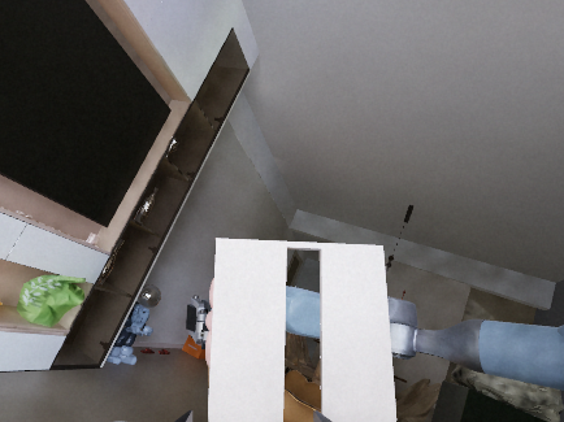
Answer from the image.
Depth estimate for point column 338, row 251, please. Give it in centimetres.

22.4 centimeters

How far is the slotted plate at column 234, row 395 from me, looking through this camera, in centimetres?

18.9 centimeters

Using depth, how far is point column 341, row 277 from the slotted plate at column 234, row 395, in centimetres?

10.0 centimeters

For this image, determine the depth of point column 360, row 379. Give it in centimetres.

19.9 centimeters

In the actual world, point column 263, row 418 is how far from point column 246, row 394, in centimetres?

1.7 centimeters

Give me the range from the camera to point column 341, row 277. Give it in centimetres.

21.8 centimeters

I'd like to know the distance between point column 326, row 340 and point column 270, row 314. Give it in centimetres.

3.8 centimeters

